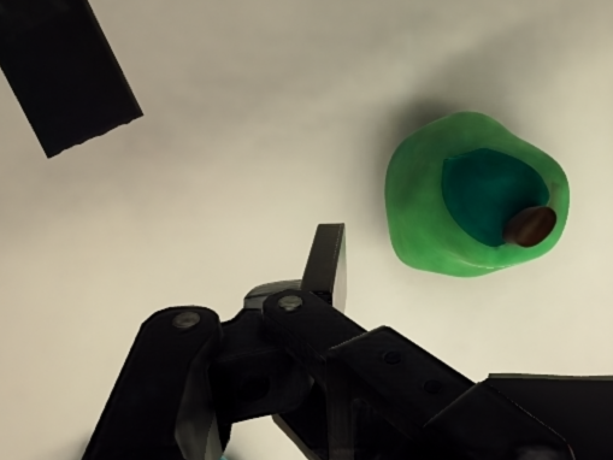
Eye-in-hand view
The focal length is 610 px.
The green pear @ (454, 184) sits 20 cm from the camera.
From the look of it, the spot at pixel (514, 96) is 25 cm from the camera.
The camera's distance to the spot at pixel (375, 169) comes out to 27 cm.
